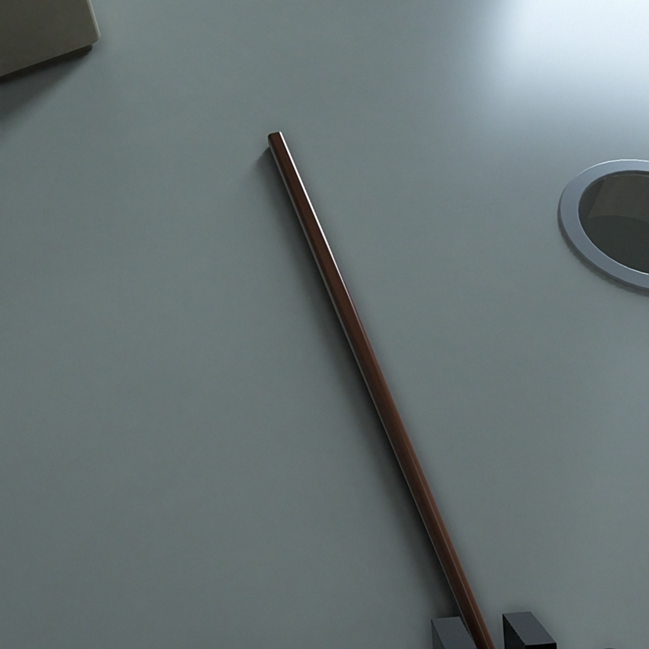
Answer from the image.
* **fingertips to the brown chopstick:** 13.5 cm
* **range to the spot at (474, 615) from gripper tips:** 0.8 cm
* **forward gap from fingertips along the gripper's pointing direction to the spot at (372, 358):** 5.3 cm
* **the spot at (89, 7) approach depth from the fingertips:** 15.3 cm
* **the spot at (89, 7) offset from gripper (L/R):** left: 15.4 cm
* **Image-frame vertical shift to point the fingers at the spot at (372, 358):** up
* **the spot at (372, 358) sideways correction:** left: 2.5 cm
